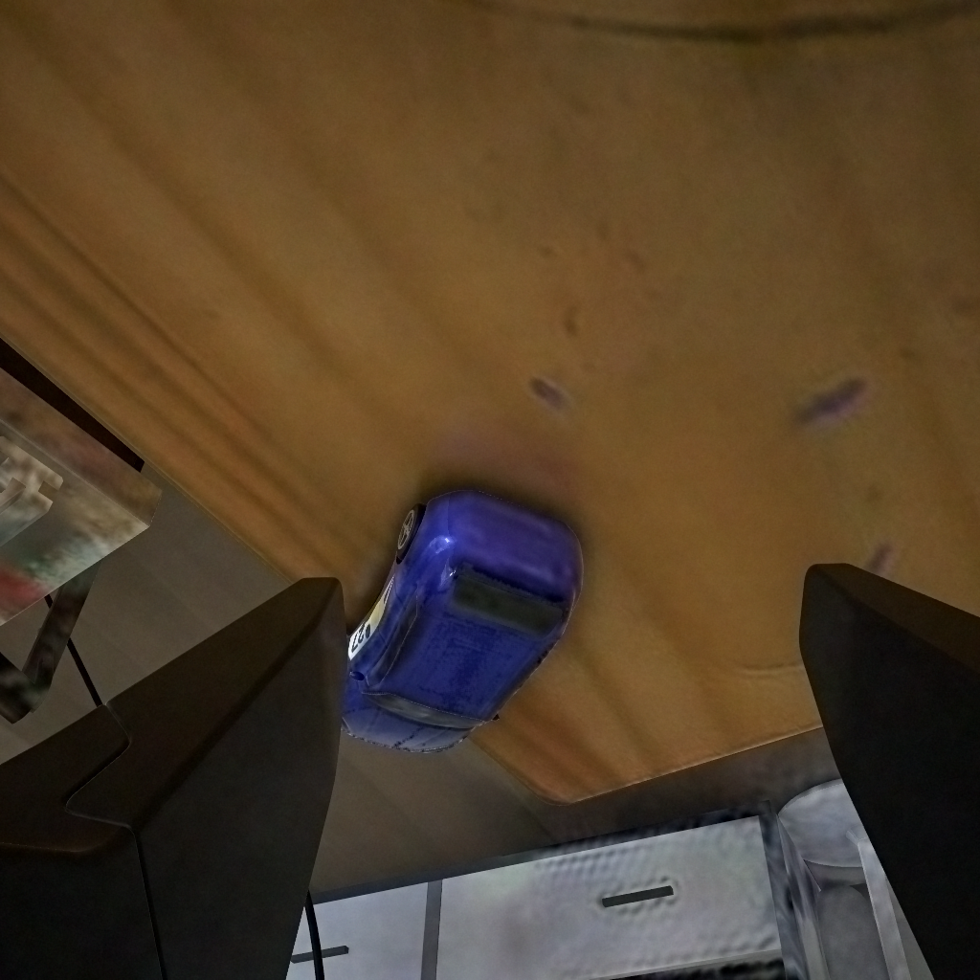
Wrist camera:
How far do the arm's fingertips sit from point <968, 77>?
87 mm.
Along the approach vector, what's the offset from the TCP to the blue toy car?
60 mm.
Given the gripper's current pointing direction, how far ahead of the fingertips is point <407, 197>?
53 mm.
Forward gap along the approach axis between gripper tips and point <208, 325>?
62 mm.
Would the gripper have to move left or right to meet the blue toy car?
Left.
Left or right of the gripper: point <208, 325>?
Left.
Give me the in-plane correction for aiming the gripper at point <407, 197>.
Left: 20 mm; up: 38 mm.
